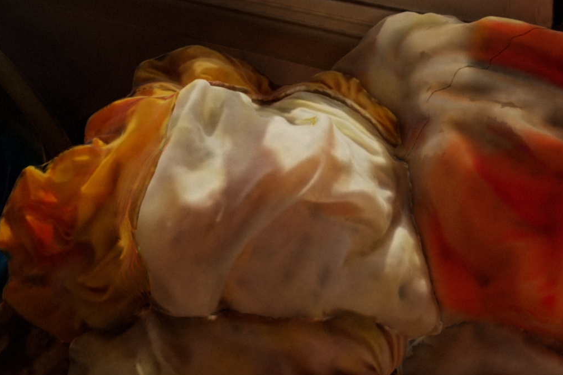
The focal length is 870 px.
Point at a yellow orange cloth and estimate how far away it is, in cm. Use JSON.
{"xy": [84, 239], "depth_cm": 51.5}
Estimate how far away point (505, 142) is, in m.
0.454
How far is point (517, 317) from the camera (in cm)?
43.9
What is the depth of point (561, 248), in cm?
40.8
